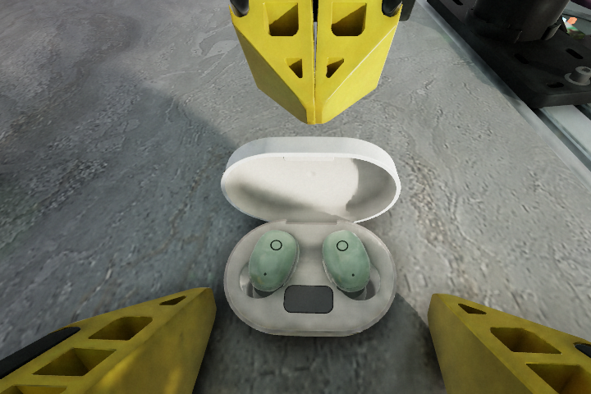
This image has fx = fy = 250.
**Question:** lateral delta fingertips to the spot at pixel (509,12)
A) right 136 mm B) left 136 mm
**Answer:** A)

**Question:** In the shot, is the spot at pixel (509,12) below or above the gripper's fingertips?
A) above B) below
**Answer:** A)

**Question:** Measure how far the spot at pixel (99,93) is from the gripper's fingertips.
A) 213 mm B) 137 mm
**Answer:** A)

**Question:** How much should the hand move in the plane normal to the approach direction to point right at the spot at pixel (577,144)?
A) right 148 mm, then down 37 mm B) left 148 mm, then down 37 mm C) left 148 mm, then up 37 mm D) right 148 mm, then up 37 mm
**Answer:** D)

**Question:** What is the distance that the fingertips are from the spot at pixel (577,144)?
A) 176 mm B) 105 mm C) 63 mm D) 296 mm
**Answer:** A)

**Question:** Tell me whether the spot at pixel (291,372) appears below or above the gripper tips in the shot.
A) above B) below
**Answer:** B)

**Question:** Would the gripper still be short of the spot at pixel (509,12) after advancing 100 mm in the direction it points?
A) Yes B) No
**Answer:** A)

